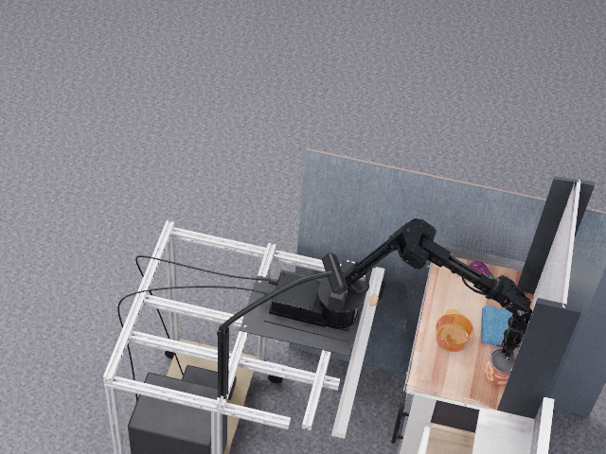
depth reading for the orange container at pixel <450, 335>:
2.70m
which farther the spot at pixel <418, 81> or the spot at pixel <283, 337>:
the spot at pixel <418, 81>
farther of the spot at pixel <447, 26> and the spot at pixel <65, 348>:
the spot at pixel <447, 26>
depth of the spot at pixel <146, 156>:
3.80m
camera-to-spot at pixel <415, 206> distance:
2.77m
